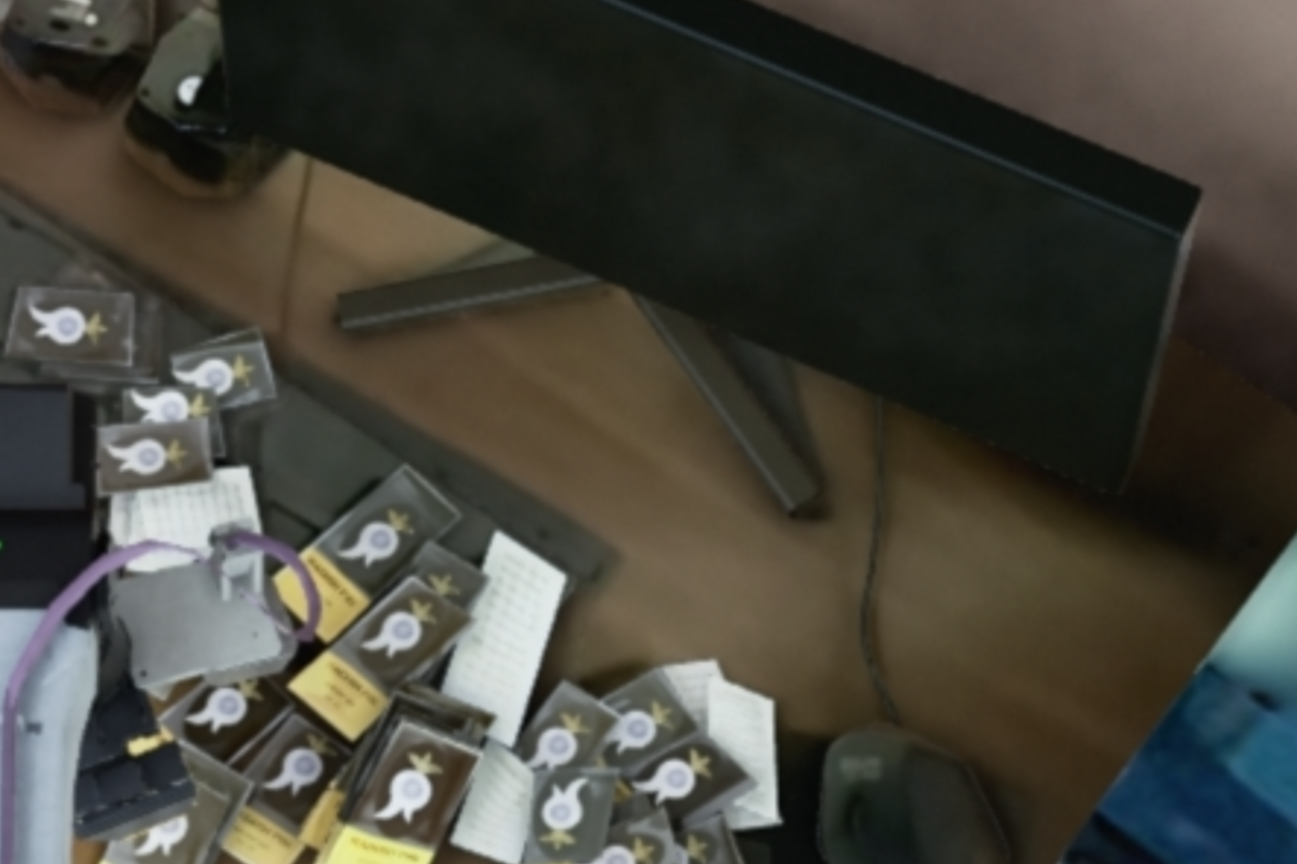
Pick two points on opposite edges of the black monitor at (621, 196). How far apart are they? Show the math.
Actual size ≈ 49.2 cm
Edge pixels: (219, 32), (1150, 412)
Size in the image = √((1150 − 219)² + (412 − 32)²) = 1006 px
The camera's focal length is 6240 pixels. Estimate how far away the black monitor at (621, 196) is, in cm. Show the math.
Distance = focal length × actual size ÷ size in the image = 6240 × 49.2 ÷ 1006 = 305.2 cm
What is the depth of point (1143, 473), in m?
3.192
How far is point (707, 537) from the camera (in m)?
3.174
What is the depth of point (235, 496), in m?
3.144
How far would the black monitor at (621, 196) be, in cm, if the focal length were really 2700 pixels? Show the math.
Distance = focal length × actual size ÷ size in the image = 2700 × 49.2 ÷ 1006 = 132.0 cm
